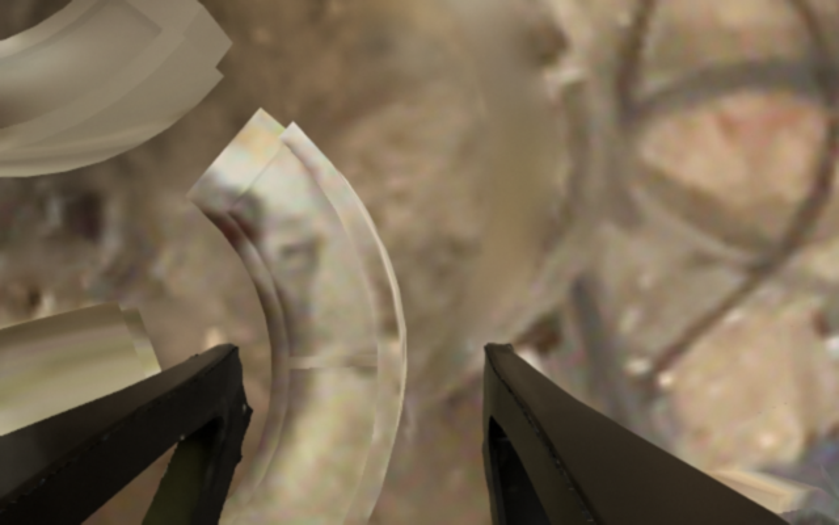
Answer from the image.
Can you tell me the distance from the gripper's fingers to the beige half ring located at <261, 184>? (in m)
0.041m
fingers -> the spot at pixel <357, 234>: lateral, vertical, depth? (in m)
0.001m left, 0.025m up, 0.008m forward
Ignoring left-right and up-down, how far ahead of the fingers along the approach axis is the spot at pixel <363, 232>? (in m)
0.008m
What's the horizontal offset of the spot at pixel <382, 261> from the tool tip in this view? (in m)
0.004m right
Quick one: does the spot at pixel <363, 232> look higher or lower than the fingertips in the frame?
higher
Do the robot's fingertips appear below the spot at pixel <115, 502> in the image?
no
